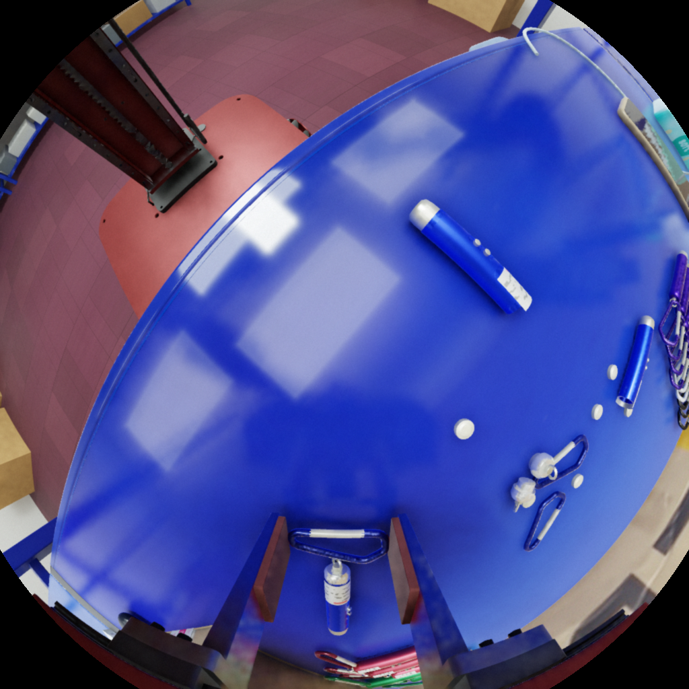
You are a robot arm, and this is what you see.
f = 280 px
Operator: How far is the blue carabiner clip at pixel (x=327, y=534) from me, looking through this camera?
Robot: 3.8 inches
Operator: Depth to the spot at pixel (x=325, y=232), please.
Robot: 4.2 inches
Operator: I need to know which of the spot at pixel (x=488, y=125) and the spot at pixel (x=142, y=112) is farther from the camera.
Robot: the spot at pixel (x=142, y=112)
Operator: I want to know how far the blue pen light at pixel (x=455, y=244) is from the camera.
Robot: 3.8 inches
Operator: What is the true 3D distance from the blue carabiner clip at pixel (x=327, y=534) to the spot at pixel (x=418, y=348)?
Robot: 3.4 inches
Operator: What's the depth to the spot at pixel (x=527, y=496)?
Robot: 3.9 inches
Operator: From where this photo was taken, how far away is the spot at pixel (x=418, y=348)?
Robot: 4.3 inches
